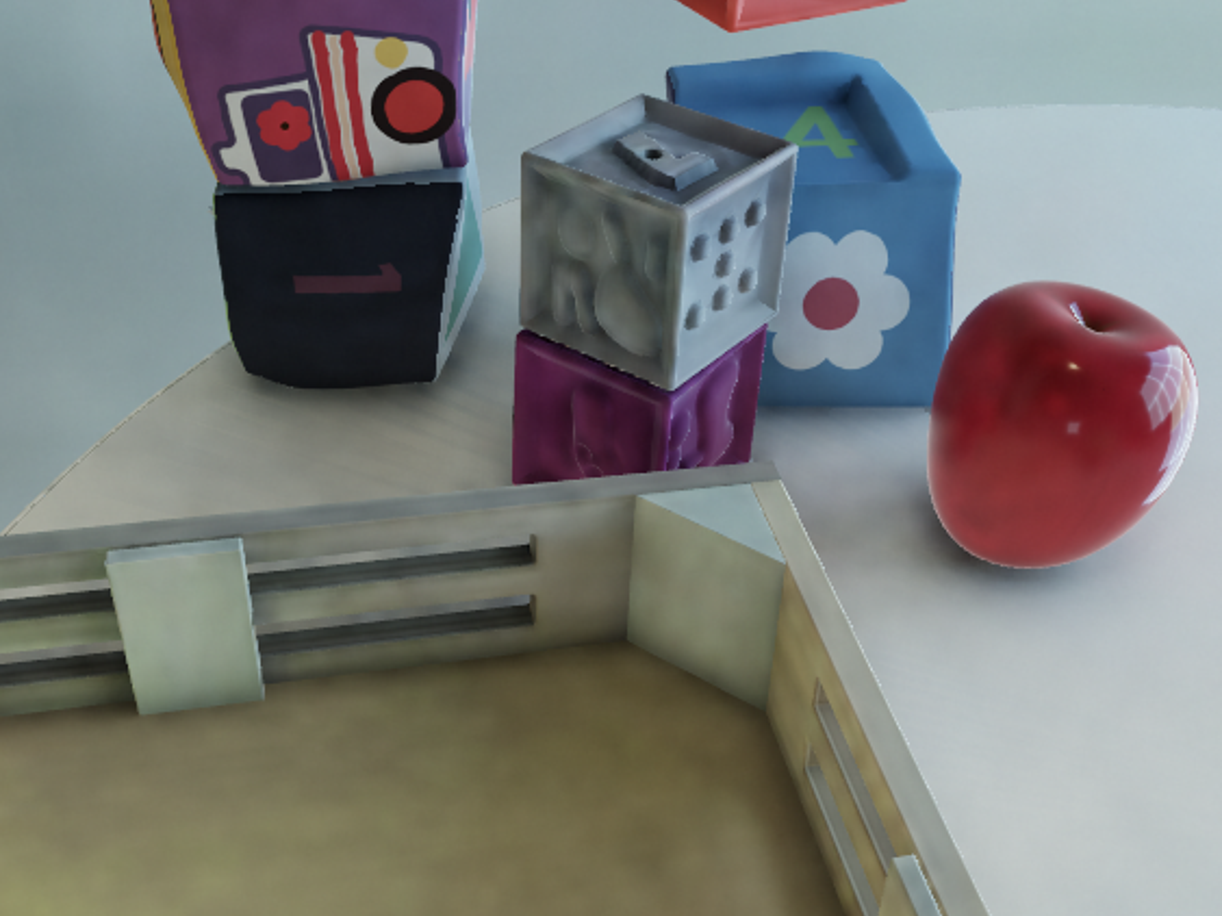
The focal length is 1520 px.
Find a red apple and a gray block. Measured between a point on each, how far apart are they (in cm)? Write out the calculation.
Red apple: at (1040, 383), depth ≈ 40.4 cm
Gray block: at (706, 211), depth ≈ 39.2 cm
Difference in the image plane ≈ 10.0 cm
Depth difference = 40.4 − 39.2 = 1.2 cm
Straight-line distance = √(difference in the image plane² + depth difference²) = √(10.0² + 1.2²) = 10.1 cm
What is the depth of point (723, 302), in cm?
41.5
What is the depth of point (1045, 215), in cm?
62.5
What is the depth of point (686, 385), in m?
0.416
